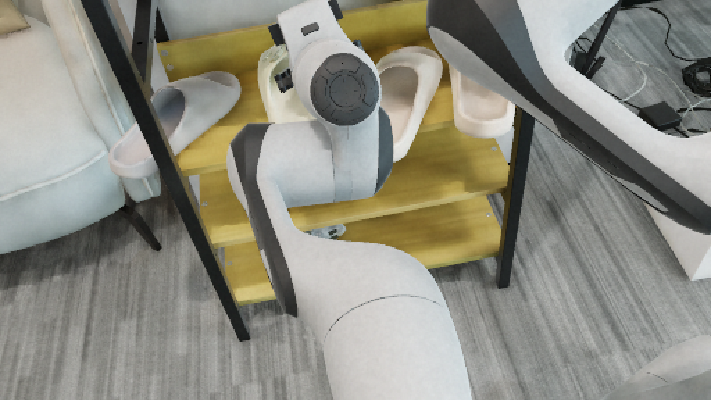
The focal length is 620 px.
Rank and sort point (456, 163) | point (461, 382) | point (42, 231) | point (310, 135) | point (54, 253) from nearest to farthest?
point (461, 382)
point (310, 135)
point (456, 163)
point (42, 231)
point (54, 253)

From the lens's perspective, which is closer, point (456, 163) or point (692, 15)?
point (456, 163)

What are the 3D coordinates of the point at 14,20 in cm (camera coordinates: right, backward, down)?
(-74.6, -136.2, -39.3)

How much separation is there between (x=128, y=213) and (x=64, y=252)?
23.0 cm

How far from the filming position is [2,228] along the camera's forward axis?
4.069ft

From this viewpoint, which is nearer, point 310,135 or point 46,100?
point 310,135

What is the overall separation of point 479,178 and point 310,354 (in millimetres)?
493

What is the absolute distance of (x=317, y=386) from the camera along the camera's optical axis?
1.221 meters

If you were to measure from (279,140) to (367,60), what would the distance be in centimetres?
12.7

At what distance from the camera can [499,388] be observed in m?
1.190

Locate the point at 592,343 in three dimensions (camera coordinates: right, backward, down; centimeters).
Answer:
(47.0, -123.6, 28.6)

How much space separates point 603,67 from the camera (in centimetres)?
180.9

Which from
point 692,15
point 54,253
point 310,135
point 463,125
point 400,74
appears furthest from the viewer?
point 692,15

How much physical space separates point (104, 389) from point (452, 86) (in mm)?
902

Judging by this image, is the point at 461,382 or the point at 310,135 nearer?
the point at 461,382

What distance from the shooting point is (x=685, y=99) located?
1.691 metres

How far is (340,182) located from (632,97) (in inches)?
52.07

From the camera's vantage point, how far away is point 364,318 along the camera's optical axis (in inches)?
18.55

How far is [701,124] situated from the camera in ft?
5.322

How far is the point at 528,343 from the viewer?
4.092ft

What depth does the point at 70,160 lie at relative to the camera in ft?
3.928

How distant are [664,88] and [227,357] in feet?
4.477

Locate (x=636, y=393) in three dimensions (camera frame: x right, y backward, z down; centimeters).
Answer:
(33.3, -73.7, 22.9)
